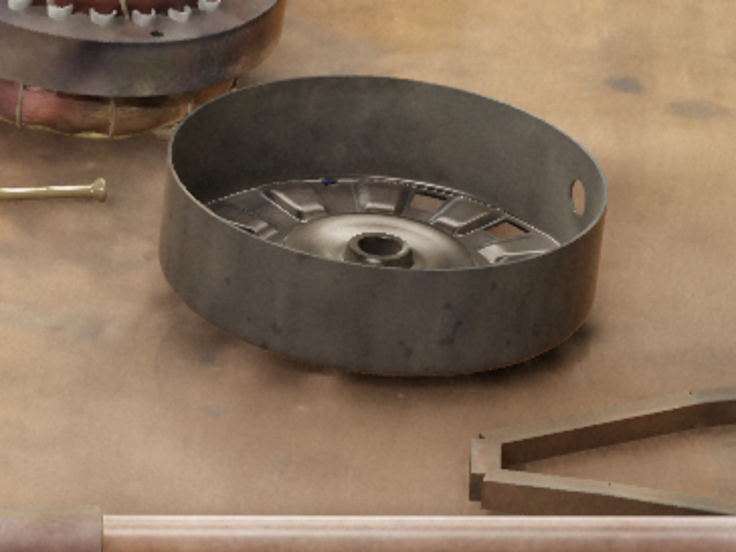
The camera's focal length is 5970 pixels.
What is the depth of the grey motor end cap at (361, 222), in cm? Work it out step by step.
Physical size: about 13.7 cm
Opposite edges: (164, 198), (600, 252)
Size in the image = sqrt((600 - 164)^2 + (252 - 198)^2) = 439 px
Depth = focal length * physical size / size in the image = 5970 * 13.7 / 439 = 186.3 cm
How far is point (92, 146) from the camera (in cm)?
199.2
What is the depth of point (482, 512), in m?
1.789
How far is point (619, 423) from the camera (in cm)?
183.0
